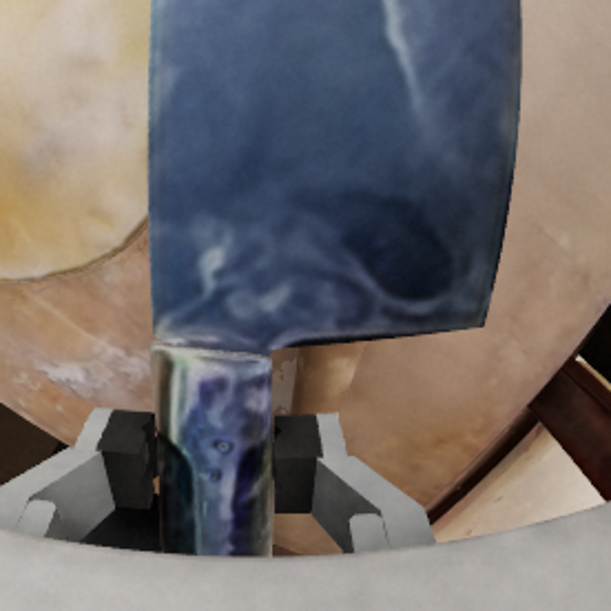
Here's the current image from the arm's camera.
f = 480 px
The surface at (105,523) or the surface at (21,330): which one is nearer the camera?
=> the surface at (21,330)
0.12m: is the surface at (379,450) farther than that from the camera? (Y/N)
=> Y
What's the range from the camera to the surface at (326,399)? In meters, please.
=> 0.186m
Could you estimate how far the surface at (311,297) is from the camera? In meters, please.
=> 0.100m
